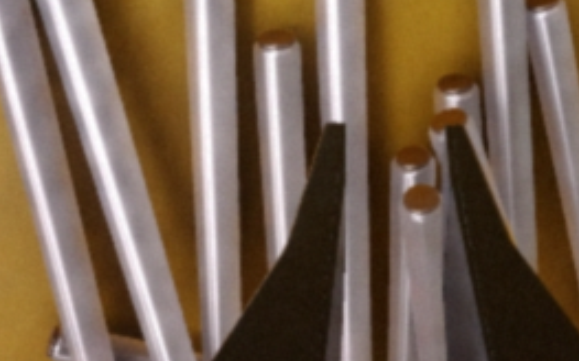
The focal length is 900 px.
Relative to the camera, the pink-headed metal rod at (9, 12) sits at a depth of 15.9 cm.
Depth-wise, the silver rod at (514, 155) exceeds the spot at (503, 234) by 7.0 cm.
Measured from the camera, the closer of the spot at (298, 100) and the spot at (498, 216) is the spot at (498, 216).
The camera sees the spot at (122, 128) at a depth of 17.3 cm.
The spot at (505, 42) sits 17.1 cm from the camera.
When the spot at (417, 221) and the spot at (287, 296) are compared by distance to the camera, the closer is the spot at (287, 296).
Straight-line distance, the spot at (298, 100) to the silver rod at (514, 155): 4.8 cm.
